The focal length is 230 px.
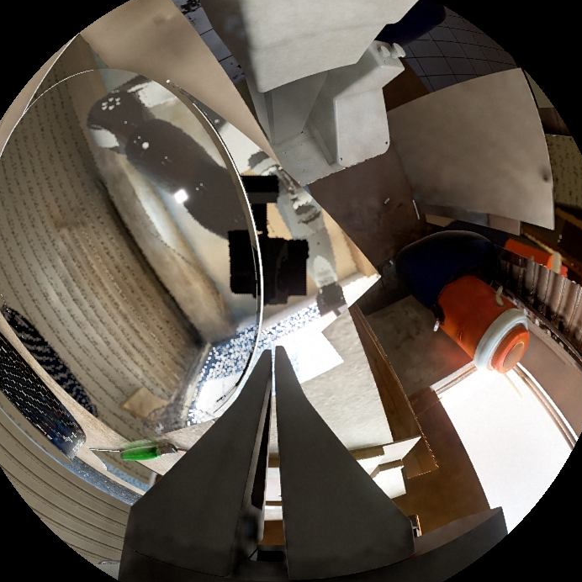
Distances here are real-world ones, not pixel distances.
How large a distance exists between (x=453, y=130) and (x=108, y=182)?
0.992 m

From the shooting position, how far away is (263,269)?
0.112 meters

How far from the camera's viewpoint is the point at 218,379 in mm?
146

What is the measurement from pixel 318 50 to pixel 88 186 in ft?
0.839

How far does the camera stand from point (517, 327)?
46.6cm

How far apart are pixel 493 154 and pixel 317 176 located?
665 mm

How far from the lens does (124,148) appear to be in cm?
7.8

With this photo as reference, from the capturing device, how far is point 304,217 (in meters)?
0.104

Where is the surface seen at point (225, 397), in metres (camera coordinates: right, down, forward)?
(-0.050, 0.083, 0.159)

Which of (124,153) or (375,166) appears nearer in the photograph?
(124,153)

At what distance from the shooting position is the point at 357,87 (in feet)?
1.284

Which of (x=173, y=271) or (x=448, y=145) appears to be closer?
(x=173, y=271)

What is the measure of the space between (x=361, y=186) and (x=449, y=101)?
599 millimetres

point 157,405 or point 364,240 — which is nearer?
point 157,405

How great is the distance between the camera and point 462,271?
725mm

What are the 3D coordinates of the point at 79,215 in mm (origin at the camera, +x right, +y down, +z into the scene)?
(-126, -46, 89)

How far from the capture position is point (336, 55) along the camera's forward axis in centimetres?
16.4
